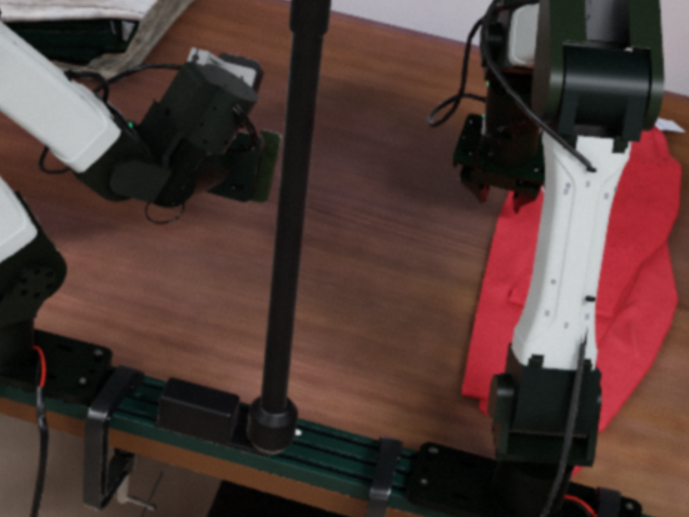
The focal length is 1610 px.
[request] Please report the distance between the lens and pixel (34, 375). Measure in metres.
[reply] ~1.45m
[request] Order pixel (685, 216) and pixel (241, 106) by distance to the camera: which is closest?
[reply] Pixel (241, 106)
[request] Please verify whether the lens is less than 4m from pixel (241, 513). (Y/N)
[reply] Y
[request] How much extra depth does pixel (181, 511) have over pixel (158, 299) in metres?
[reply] ~0.78m
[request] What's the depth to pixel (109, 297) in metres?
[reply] ~1.59m
